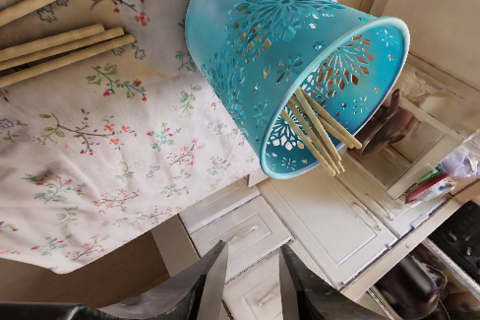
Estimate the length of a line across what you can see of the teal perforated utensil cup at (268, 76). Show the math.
Real size ~ 17.9 cm
Edge pixels: (188, 51), (375, 111)
Apparent size = sqrt((375 - 188)**2 + (111 - 51)**2) = 196 px
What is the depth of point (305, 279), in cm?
8.6
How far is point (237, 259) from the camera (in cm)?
79.1
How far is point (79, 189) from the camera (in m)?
0.270
